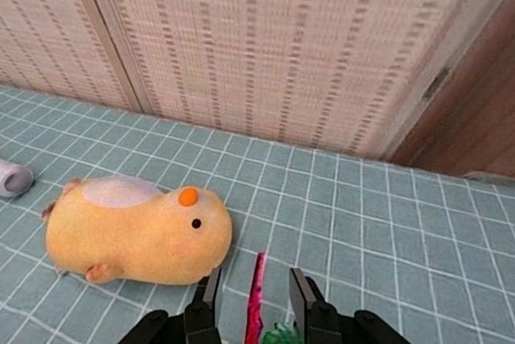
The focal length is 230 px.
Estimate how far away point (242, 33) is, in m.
0.318
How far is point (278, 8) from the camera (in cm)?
28.4
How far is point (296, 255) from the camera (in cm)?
29.3
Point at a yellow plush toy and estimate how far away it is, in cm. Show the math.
Location: (189, 240)
Edge pixels: (47, 227), (231, 231)
Apparent size = √((231 − 47)² + (231 − 227)²) = 184 px
Physical size ≈ 18.7 cm
Distance = focal length × physical size / apparent size = 230 × 18.7 / 184 = 23.4 cm
